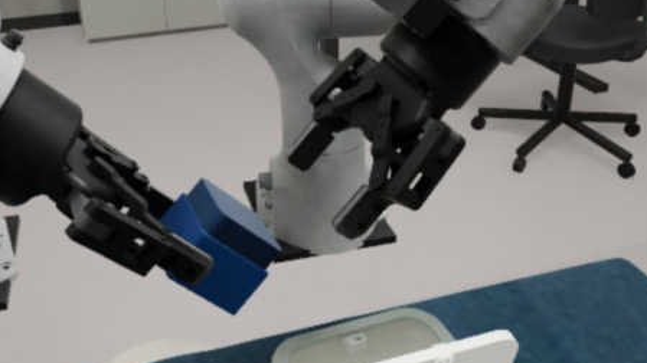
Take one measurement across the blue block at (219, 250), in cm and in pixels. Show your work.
True size ≈ 8.7 cm
Edge pixels: (165, 213), (263, 280)
Size in pixels = √((263 - 165)² + (280 - 213)²) = 119 px
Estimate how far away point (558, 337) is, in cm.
80.5
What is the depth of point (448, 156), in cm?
47.3
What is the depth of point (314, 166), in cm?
91.7
